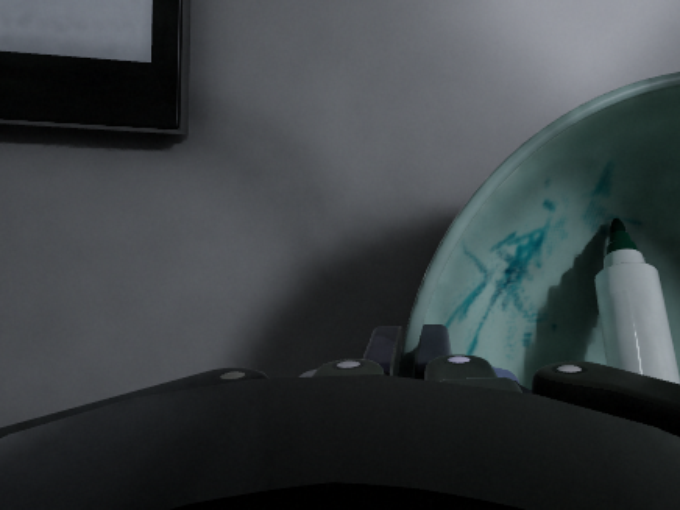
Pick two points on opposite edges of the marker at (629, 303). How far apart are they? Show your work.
Real size ≈ 1.8 cm
Endpoints: (598, 310), (662, 297)
Size in the image = √((662 - 598)² + (310 - 297)²) = 65 px
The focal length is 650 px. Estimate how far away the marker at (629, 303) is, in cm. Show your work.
Distance = focal length · real size / size in the image = 650 · 1.8 / 65 = 18.0 cm
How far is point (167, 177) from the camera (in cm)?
21.5
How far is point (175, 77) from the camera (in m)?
0.198
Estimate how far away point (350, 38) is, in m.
0.224
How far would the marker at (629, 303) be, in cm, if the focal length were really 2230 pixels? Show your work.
Distance = focal length · real size / size in the image = 2230 · 1.8 / 65 = 61.8 cm
